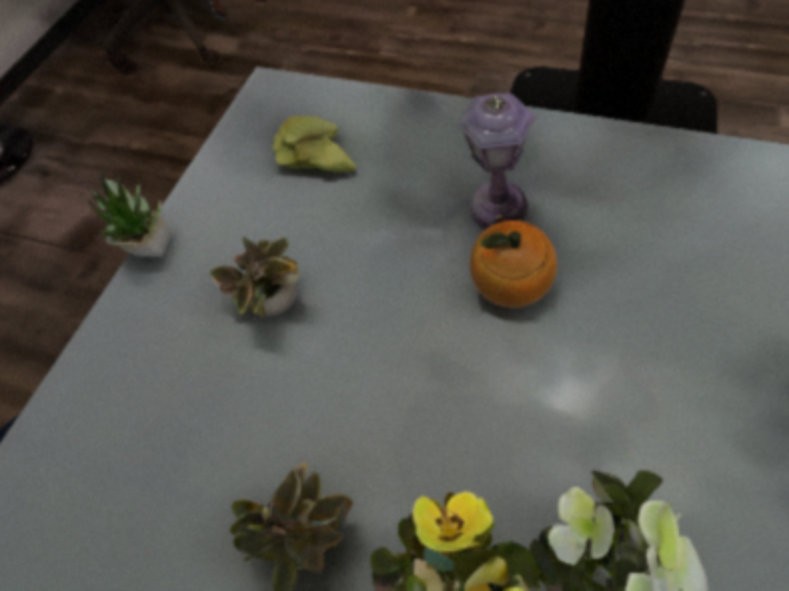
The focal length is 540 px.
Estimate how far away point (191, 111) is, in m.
1.950
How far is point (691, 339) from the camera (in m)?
0.595
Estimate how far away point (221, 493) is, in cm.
54.8
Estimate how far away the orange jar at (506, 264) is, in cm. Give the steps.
Physical size ≈ 9.7 cm
Edges: (468, 264), (556, 264)
Size in the image = 556 - 468 = 88 px
Distance from the camera = focal length × physical size / size in the image = 540 × 9.7 / 88 = 59.5 cm
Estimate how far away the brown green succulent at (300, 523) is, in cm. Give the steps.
Physical size ≈ 9.6 cm
Edges: (246, 555), (348, 496)
Size in the image = √((348 - 246)² + (555 - 496)²) = 118 px
Distance from the camera = focal length × physical size / size in the image = 540 × 9.6 / 118 = 43.9 cm
